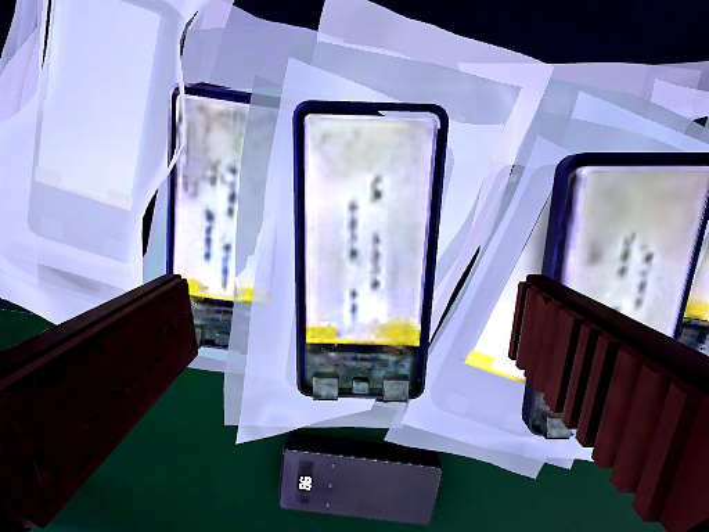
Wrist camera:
the open power bank located at (382, 243) ↔ pixel (189, 331) distance ... 0.086 m.
camera range to the translucent packaging located at (586, 108) ... 0.150 m.
line length the translucent packaging located at (586, 108) to pixel (582, 191) ... 0.049 m.
the open power bank located at (382, 243) z-depth ... 0.141 m.
pixel (359, 248) distance from pixel (208, 250) ... 0.084 m.
camera-to-pixel (359, 248) distance ... 0.141 m.
